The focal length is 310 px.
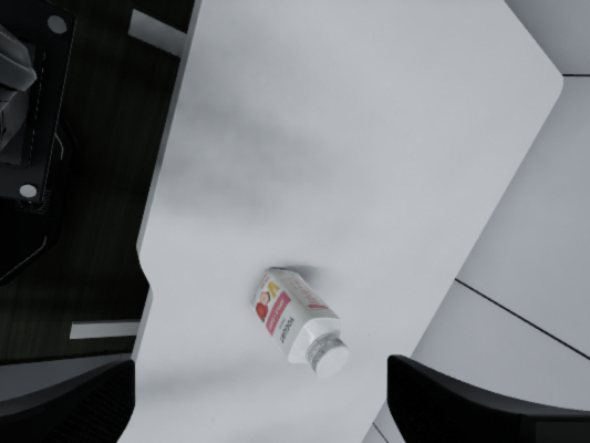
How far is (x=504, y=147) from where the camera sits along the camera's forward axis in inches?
21.21

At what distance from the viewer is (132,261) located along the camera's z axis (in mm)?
1042

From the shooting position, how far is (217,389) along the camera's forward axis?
418 millimetres

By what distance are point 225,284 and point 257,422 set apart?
29.5cm

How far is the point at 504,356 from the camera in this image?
57.4 centimetres

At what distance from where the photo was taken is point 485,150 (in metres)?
0.513

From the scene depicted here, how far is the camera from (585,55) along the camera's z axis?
0.492m

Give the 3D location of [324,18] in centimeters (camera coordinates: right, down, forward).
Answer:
(2.6, -18.6, 28.8)

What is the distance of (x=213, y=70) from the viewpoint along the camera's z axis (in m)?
0.254

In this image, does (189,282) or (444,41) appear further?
(444,41)

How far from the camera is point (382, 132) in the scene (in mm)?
383

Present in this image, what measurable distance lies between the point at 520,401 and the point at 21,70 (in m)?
0.154

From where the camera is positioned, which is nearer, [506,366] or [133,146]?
[506,366]

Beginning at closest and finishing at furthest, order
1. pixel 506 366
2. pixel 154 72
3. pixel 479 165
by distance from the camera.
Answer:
pixel 479 165 < pixel 506 366 < pixel 154 72

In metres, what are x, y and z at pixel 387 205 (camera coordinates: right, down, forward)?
(0.128, -0.022, 0.445)

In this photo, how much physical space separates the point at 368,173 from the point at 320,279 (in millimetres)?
157

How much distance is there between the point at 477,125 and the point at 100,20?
2.900 ft
